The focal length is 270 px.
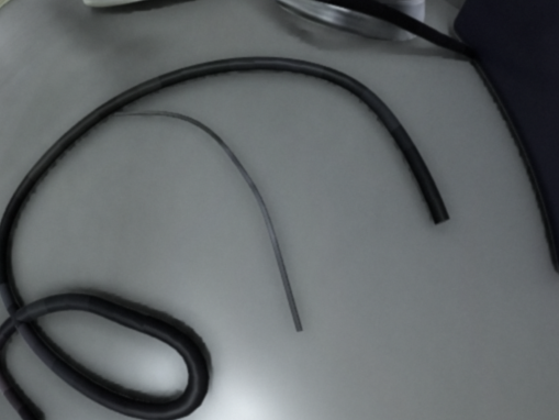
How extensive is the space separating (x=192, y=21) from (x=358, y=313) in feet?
0.791

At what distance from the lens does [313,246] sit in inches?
4.88

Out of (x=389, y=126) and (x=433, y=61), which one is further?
(x=433, y=61)

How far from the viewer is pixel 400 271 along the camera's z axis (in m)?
0.122

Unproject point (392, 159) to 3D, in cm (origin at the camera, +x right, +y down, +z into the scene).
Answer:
(6.4, -2.8, 14.4)

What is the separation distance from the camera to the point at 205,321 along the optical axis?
10.9cm

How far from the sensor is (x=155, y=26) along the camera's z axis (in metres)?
0.182

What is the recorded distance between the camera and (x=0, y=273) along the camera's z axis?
96mm

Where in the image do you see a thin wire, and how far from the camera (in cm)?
(158,113), 14.3 cm

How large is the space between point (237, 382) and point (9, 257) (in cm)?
15.4

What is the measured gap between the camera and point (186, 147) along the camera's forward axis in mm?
138

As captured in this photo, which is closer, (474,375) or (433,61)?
(474,375)

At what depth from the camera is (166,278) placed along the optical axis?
11.4cm

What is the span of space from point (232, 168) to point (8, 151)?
18.4cm

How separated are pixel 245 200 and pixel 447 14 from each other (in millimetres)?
346

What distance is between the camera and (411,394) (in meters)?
0.101

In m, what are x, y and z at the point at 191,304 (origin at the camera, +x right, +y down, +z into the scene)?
(-0.038, 0.041, 0.111)
